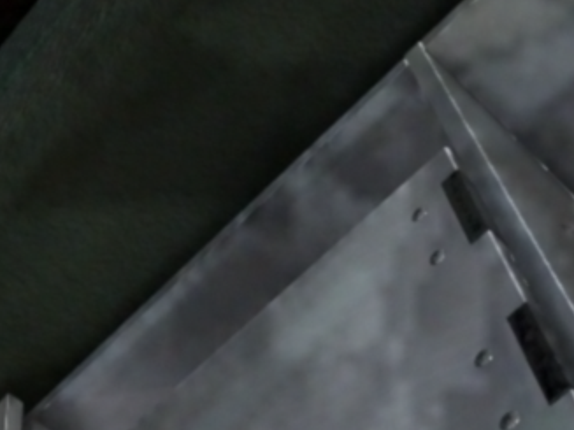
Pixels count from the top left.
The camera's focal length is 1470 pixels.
Along the viewing direction, how far away is the surface at (378, 246) in inches?
20.7 inches.
Distance of the surface at (69, 93) from the lens in inches?
26.4 inches.
Could you estimate how far the surface at (430, 278) is from the camera in inches?
19.1 inches.
I need the actual distance from the surface at (430, 278) to the surface at (69, 93), not the on-screen one. (Unit: inches)
9.8 inches.
does the surface at (6, 58) exceed 20 inches in distance from the camera
(Y/N)
Y.
How far off is the surface at (278, 139) from whoever took this picture in inches?
27.0 inches.
